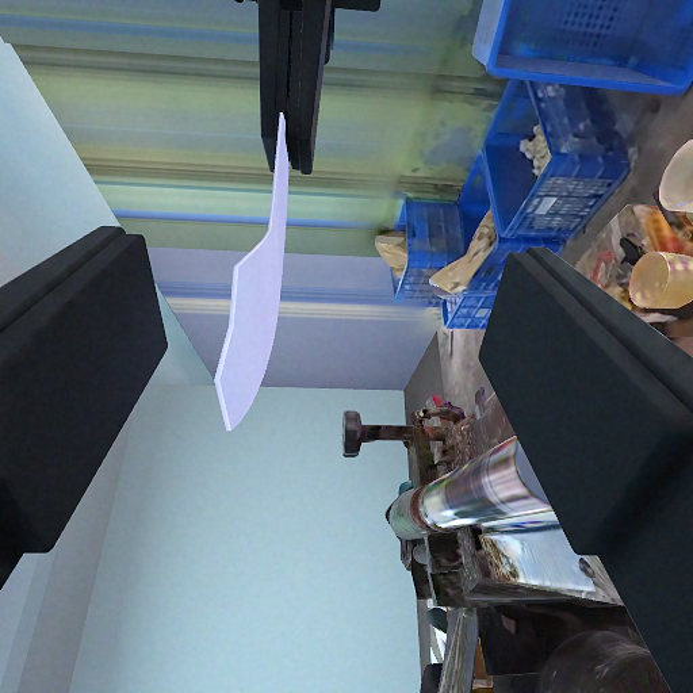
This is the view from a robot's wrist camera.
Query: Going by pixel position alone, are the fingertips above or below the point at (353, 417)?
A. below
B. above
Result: B.
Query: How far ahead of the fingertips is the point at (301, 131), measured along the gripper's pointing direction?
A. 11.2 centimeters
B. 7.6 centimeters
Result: B.
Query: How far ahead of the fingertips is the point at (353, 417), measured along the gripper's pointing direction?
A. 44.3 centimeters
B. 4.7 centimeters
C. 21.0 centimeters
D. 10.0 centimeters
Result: C.
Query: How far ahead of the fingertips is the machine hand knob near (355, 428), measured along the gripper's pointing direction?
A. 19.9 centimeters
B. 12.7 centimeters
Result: A.
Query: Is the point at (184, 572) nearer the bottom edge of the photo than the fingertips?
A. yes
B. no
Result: A.
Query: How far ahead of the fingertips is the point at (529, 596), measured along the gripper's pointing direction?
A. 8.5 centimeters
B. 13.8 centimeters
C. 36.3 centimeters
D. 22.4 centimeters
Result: A.
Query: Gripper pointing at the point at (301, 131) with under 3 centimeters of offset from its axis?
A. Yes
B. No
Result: A.
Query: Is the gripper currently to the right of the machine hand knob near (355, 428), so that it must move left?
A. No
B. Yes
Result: A.
